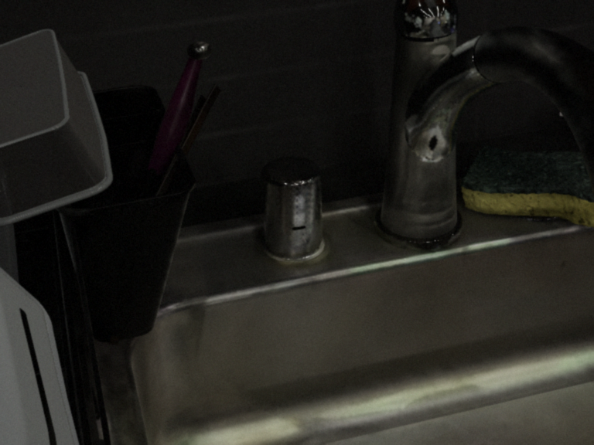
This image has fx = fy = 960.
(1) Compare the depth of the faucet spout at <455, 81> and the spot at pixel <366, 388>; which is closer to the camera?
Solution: The faucet spout at <455, 81>
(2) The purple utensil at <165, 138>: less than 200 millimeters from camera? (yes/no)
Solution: No
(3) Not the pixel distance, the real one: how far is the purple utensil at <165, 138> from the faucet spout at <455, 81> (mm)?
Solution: 184 millimeters
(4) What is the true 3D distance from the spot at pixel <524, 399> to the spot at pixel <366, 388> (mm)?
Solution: 126 millimeters
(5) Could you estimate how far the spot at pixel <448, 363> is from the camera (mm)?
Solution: 755 millimeters
